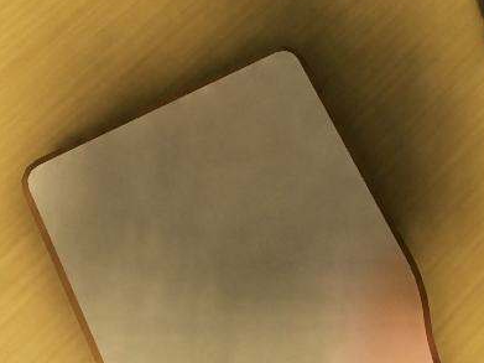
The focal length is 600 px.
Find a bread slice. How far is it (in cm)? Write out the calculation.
Location: (214, 213)
Opposite edges: (90, 350), (393, 222)
Size in pixels = √((393 - 90)² + (350 - 222)²) = 329 px
Physical size ≈ 9.7 cm
Depth = focal length × physical size / size in pixels = 600 × 9.7 / 329 = 17.7 cm
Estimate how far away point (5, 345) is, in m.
0.193
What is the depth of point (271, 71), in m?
0.191
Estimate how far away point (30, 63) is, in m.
0.212
